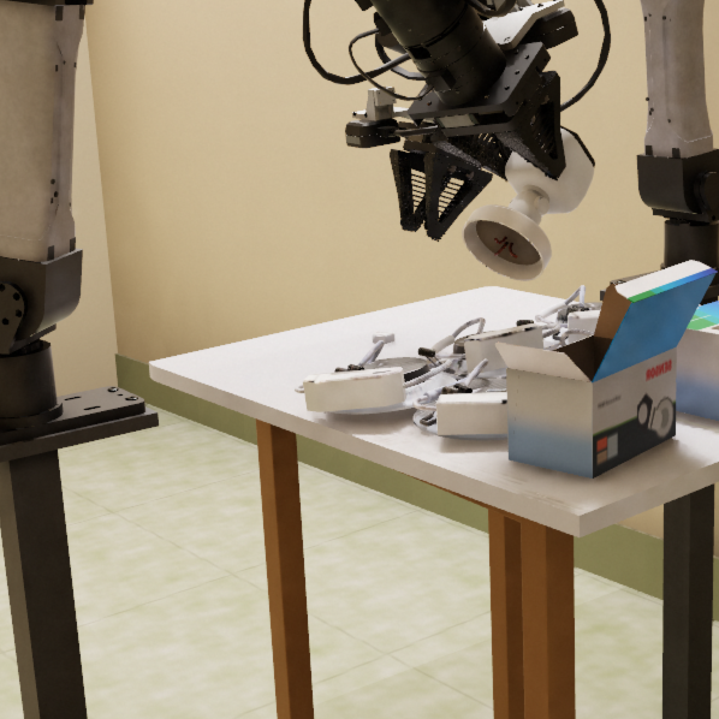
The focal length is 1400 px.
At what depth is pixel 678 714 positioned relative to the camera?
1719 millimetres

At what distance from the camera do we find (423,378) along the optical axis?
117.2cm

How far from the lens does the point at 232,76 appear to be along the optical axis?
2.762 meters

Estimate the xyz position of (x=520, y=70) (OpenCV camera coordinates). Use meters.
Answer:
(0.116, -0.208, 1.010)

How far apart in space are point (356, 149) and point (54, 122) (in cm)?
145.8

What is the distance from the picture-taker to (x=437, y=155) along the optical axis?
4.265 feet

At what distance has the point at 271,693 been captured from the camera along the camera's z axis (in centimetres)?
190.2

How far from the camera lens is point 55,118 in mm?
1072

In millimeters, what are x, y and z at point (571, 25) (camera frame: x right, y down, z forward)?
(161, -254, 1067)

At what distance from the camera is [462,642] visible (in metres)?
2.018

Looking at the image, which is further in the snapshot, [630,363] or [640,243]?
[640,243]

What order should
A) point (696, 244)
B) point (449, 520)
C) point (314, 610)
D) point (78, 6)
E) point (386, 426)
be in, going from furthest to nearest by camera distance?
1. point (449, 520)
2. point (314, 610)
3. point (696, 244)
4. point (386, 426)
5. point (78, 6)

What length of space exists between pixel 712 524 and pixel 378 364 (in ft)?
2.040

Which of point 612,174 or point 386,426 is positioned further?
point 612,174

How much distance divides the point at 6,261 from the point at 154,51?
1.975 m

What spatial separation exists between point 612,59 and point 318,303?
87.9cm

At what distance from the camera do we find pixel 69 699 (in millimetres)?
1213
